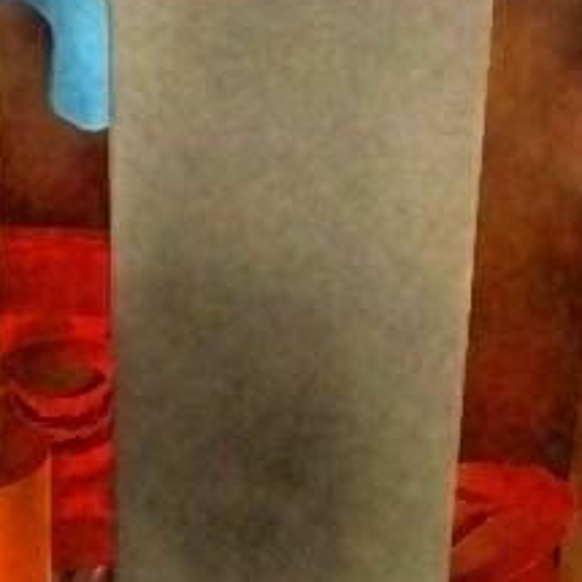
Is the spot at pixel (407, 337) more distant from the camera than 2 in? yes
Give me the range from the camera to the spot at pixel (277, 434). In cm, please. 8.9 cm
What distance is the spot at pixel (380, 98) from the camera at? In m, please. 0.084 m
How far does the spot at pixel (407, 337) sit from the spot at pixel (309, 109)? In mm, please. 14 mm
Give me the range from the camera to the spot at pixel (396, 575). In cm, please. 9.2 cm
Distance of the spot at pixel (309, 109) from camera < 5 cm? no
